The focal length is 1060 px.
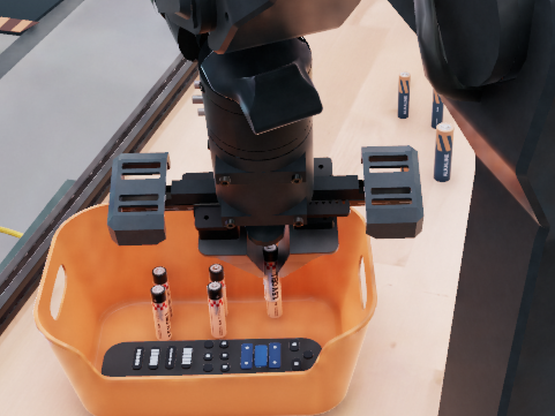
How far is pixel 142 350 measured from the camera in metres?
0.686

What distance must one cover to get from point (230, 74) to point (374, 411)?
26.3 cm

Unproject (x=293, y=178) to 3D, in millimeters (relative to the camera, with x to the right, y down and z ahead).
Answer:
(8, -16, 558)

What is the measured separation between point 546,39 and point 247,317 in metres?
0.531

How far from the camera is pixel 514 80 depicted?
0.792 feet

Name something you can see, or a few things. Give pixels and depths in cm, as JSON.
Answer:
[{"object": "copper top battery", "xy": [444, 140], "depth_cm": 84.3}]

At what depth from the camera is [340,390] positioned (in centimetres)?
65.3

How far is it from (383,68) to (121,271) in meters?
0.396

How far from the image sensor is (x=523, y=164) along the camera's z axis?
9.81 inches

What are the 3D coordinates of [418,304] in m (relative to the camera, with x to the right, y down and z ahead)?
(0.099, 0.068, 0.747)

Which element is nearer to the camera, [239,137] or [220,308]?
[239,137]

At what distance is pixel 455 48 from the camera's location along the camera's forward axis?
249mm

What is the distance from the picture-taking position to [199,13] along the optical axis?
18.38 inches

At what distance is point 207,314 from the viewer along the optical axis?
2.438 feet

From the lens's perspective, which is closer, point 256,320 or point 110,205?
point 110,205

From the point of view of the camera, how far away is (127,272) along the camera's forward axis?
0.745 metres

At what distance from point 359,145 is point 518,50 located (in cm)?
68.4
